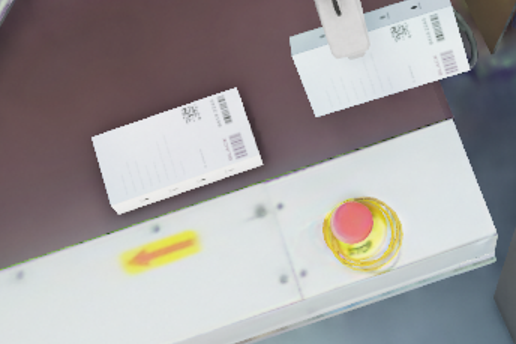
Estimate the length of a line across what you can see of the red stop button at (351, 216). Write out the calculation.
True size ~ 4.4 cm
Endpoints: (351, 201), (351, 244)
Size in the image = 244 - 201 = 43 px
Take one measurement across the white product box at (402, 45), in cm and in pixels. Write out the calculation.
True size ~ 16.0 cm
Endpoints: (301, 78), (458, 28)
Size in the image = sqrt((458 - 301)**2 + (78 - 28)**2) = 165 px
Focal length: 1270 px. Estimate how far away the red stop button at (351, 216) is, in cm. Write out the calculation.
Depth = focal length * true size / size in the image = 1270 * 4.4 / 43 = 130.0 cm
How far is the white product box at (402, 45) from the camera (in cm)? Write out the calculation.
Depth = focal length * true size / size in the image = 1270 * 16.0 / 165 = 123.2 cm
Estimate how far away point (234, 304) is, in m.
1.297
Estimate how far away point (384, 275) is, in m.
1.300
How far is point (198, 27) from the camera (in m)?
1.402
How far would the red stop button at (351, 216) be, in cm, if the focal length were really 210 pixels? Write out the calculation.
Depth = focal length * true size / size in the image = 210 * 4.4 / 43 = 21.5 cm
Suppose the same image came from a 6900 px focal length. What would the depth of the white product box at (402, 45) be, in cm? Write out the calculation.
Depth = focal length * true size / size in the image = 6900 * 16.0 / 165 = 669.1 cm
